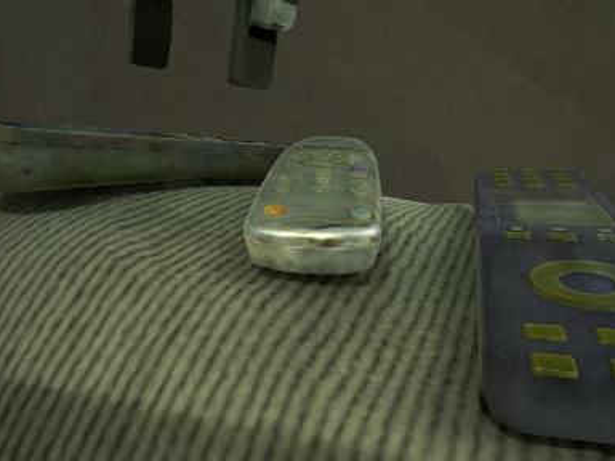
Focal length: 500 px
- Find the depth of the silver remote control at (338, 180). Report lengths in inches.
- 7.6 inches.
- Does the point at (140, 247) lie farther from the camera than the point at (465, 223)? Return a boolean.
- False
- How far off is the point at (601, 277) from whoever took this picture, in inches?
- 4.9 inches.
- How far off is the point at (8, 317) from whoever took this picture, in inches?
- 6.5 inches.
